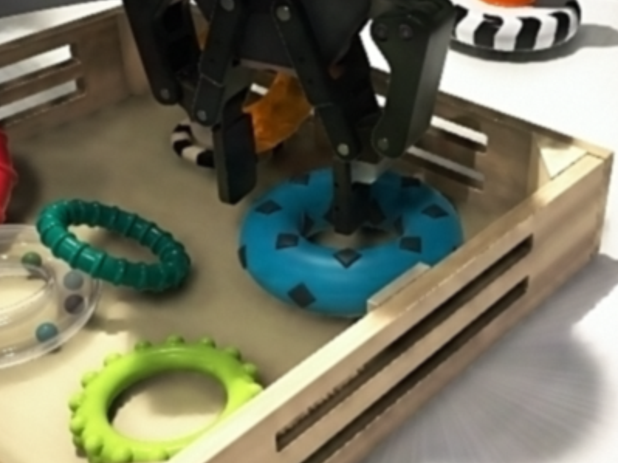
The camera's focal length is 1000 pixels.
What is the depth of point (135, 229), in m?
0.44
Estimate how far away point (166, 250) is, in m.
0.43
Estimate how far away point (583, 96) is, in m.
0.61
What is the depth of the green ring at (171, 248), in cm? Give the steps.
Physical size ≈ 6.3 cm
Edge pixels: (38, 217), (188, 274)
Apparent size = √((188 - 38)² + (274 - 217)²) = 160 px
Depth = focal length · physical size / apparent size = 1000 · 6.3 / 160 = 39.4 cm
